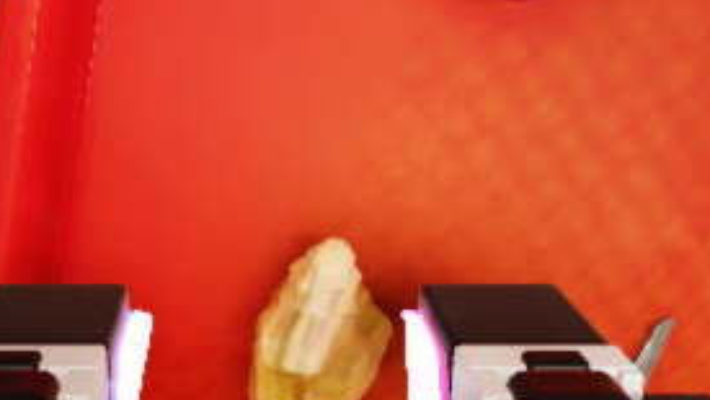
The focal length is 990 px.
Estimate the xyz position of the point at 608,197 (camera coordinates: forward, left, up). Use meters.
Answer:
(0.231, -0.056, 0.000)

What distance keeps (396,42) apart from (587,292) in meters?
0.074

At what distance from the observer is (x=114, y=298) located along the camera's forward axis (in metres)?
0.172

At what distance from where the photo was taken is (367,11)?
0.217 m

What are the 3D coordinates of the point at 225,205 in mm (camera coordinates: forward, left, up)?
(226, 30, -1)

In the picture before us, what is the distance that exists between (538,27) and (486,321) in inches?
3.12

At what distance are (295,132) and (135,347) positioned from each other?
76mm

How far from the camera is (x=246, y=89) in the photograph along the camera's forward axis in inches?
8.64

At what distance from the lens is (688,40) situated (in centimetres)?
22.4

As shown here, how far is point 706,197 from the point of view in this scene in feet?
0.763

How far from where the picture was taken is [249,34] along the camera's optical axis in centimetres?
21.7

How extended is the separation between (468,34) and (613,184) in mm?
48

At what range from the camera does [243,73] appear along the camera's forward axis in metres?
0.219

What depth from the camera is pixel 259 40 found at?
21.7cm
